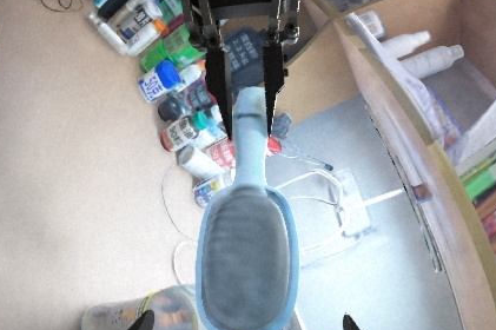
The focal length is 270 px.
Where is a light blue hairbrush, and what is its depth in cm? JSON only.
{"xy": [231, 279], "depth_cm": 11.4}
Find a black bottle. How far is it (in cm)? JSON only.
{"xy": [112, 6], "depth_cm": 44.4}
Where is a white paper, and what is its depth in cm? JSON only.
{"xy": [477, 134], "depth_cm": 28.8}
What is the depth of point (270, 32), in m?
0.14
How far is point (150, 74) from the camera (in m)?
0.52
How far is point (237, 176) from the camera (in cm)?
15.4
